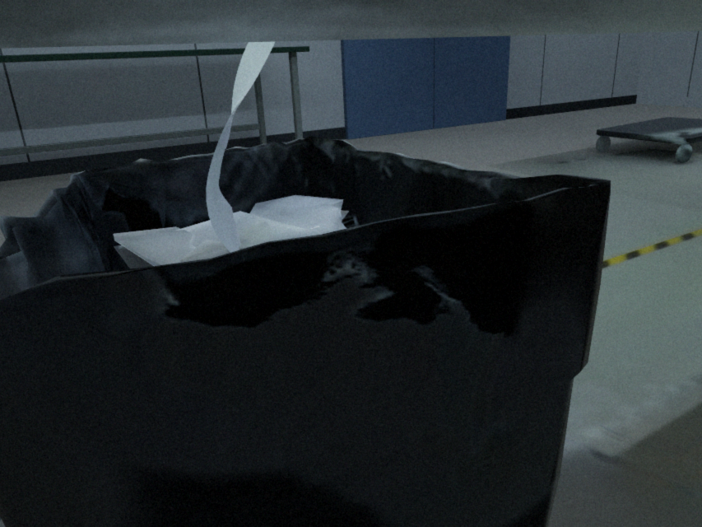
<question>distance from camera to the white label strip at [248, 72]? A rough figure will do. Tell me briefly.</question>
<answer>That's 38 centimeters.</answer>
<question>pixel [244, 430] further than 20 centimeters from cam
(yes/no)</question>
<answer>Yes.</answer>
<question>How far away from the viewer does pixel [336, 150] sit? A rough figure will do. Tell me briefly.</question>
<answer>Its depth is about 63 centimeters.</answer>
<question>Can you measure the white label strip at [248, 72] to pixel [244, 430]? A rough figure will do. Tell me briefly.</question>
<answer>~24 centimeters</answer>
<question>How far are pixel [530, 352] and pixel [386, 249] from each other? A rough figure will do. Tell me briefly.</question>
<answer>roughly 18 centimeters</answer>
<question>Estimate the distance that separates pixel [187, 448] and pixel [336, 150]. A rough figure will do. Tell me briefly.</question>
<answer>Best guess: 40 centimeters.</answer>
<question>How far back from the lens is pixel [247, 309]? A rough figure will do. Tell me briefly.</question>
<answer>30 centimeters or so.</answer>
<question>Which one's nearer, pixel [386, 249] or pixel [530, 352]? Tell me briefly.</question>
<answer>Closer: pixel [386, 249]</answer>
